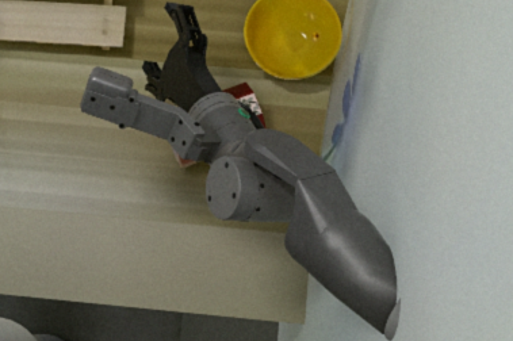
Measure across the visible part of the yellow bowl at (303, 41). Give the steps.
Physical span ~ 12.2 cm
Edges: (249, 11), (336, 55)
Span in pixels = sqrt((336 - 249)**2 + (55 - 11)**2) = 97 px
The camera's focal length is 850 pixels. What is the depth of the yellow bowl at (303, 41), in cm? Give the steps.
Distance = focal length * physical span / span in pixels = 850 * 12.2 / 97 = 106.9 cm
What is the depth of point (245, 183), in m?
0.745
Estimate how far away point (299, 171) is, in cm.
72.1
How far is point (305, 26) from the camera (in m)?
1.110
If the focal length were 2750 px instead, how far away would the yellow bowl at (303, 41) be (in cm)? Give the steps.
Distance = focal length * physical span / span in pixels = 2750 * 12.2 / 97 = 345.9 cm
